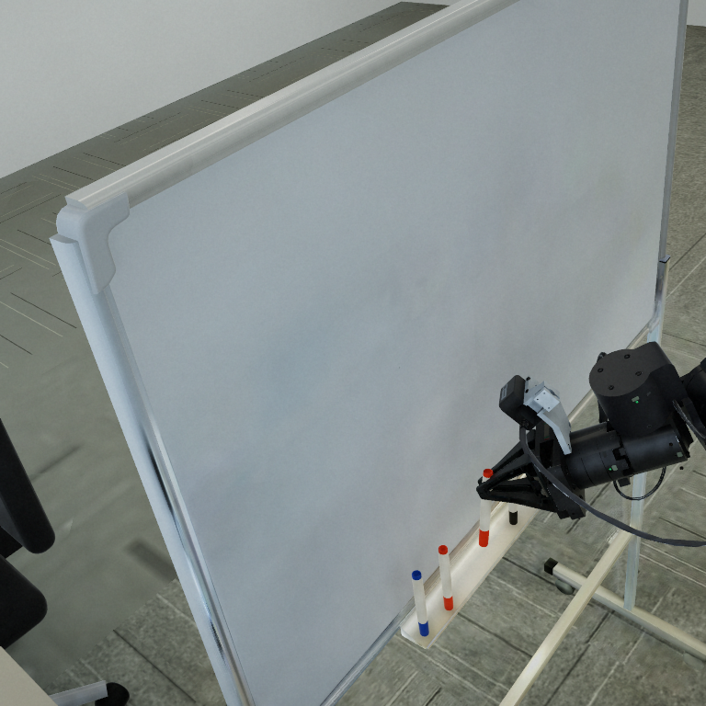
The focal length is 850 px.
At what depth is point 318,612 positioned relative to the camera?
31.54 inches

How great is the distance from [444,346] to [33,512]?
0.819 m

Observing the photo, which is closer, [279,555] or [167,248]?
[167,248]

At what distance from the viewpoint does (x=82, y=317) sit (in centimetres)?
51.4

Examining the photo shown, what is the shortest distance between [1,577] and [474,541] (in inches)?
33.97

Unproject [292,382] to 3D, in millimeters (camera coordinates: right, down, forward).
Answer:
(-48, 24, 672)

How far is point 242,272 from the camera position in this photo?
593 mm

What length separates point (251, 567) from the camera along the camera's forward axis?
27.53 inches

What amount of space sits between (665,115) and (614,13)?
9.52 inches

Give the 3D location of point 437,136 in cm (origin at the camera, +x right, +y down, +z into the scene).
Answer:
(7.2, -18.6, 72.9)

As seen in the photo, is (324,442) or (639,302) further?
(639,302)

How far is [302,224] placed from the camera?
62.8 cm

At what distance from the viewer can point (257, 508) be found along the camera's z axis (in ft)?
2.242

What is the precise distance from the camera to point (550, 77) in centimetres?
85.2

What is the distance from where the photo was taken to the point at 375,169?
2.218 feet

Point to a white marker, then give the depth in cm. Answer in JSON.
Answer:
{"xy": [441, 555], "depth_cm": 89.8}

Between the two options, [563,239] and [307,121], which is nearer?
[307,121]

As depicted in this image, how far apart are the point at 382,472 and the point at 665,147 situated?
2.134 feet
